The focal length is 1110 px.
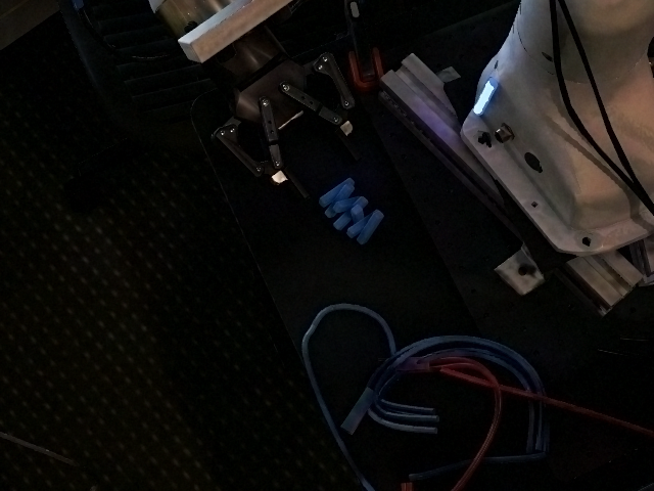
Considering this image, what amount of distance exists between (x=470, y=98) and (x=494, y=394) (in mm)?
277

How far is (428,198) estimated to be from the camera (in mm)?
1071

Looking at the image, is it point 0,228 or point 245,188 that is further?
point 0,228

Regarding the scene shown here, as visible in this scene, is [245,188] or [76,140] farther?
[76,140]

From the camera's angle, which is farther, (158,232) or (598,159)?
(158,232)

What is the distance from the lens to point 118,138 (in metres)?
1.859

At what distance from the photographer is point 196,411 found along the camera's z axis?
5.624ft

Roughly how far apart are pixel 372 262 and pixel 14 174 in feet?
3.213

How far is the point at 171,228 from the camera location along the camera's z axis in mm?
1806

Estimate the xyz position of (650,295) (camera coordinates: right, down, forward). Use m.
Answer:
(0.303, 0.046, 1.038)

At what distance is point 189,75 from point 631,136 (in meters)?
0.647

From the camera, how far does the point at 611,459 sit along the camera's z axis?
98.5 cm

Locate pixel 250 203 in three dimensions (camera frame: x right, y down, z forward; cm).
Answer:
(-7.4, -4.1, 108.3)

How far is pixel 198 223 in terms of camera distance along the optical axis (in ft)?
5.926

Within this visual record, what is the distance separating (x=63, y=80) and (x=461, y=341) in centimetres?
112.5

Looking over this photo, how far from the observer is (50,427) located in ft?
5.623

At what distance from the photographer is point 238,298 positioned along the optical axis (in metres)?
1.764
